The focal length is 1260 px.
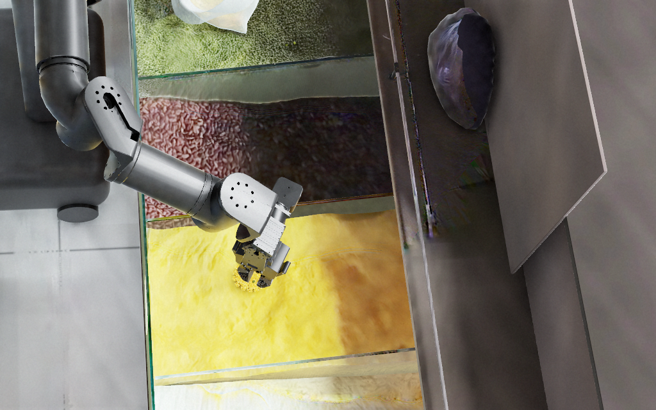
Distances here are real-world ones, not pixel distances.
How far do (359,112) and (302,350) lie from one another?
0.555m

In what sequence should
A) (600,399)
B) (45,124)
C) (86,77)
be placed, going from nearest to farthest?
(600,399), (86,77), (45,124)

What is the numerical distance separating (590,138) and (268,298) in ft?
2.469

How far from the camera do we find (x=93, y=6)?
11.018ft

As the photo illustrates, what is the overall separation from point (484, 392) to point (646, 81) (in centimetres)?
58.4

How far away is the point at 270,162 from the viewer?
2535 millimetres

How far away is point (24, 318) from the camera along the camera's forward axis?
2999 mm

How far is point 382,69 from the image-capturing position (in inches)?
91.79

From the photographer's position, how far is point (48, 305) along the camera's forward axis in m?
3.020

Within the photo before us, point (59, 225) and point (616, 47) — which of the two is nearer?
point (616, 47)

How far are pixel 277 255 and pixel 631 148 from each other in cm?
62.4

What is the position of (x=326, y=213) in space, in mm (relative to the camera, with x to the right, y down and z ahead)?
(-3, 16, 2377)

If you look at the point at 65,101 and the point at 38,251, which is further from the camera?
the point at 38,251

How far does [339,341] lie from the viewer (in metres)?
2.291

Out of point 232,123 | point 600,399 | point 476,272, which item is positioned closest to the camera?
point 600,399

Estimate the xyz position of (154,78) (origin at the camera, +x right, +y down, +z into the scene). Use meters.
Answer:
(-0.336, -0.245, 2.440)

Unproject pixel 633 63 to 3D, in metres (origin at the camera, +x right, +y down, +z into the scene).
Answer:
(0.510, -0.235, 2.102)

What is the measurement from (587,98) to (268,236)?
56.7 cm

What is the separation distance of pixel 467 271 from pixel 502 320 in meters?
0.104

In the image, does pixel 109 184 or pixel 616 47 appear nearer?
pixel 616 47

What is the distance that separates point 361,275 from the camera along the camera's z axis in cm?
234.8

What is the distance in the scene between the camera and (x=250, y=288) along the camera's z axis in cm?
234.7

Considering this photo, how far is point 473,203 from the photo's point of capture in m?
2.250
